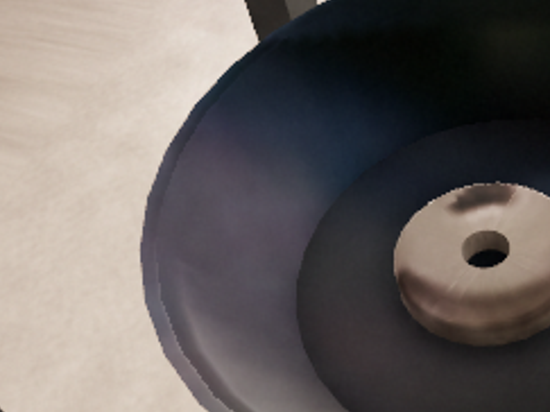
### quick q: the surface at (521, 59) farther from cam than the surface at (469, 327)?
Yep

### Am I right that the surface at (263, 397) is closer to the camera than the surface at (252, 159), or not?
Yep

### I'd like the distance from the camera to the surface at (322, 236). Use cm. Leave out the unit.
35.8

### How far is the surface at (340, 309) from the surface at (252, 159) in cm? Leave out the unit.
5.4

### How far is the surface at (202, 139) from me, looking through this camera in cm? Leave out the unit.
34.3

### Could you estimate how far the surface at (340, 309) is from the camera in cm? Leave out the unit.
33.8

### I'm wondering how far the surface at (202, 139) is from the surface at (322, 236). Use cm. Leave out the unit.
4.9

